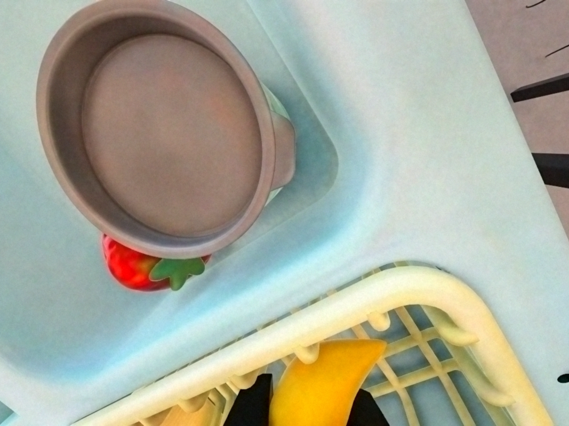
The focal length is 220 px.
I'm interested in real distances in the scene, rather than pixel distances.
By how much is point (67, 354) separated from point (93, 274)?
0.041 meters

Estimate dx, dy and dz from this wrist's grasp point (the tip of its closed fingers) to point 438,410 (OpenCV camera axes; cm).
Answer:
(7.5, 2.3, 1.4)

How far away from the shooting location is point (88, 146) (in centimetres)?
7.4

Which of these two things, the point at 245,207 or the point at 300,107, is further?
the point at 300,107

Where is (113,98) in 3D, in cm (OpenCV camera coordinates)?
(-4.9, -3.3, 6.8)

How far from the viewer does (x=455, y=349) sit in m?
0.073

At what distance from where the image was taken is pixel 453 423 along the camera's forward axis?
0.353 feet

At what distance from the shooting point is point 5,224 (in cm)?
12.0

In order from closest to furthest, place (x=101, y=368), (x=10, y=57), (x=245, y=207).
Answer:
(x=245, y=207), (x=101, y=368), (x=10, y=57)

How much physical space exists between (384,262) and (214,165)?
57 mm

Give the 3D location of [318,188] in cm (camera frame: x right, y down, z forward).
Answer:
(1.8, -1.3, 11.5)

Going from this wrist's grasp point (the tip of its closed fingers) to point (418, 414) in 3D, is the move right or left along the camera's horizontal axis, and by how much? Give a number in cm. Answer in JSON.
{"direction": "right", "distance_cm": 6.6}

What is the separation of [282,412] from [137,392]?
0.056m

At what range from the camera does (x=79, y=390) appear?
9.9cm

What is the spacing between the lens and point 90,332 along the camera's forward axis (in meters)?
0.120

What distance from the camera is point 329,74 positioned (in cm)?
5.1

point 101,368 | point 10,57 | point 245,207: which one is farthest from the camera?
point 10,57

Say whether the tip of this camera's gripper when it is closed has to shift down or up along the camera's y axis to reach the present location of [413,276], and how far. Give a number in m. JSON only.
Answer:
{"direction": "up", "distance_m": 0.069}

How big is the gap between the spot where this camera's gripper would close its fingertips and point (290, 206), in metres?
0.091

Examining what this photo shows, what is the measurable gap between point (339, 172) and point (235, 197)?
0.054 metres

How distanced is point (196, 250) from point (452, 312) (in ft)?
0.234

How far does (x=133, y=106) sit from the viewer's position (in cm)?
6.8

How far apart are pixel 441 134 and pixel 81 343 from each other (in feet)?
0.554

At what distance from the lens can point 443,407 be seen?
115 millimetres

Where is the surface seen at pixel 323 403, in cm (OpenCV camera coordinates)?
(1.3, 5.9, 6.8)

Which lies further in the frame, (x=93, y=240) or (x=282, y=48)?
(x=93, y=240)
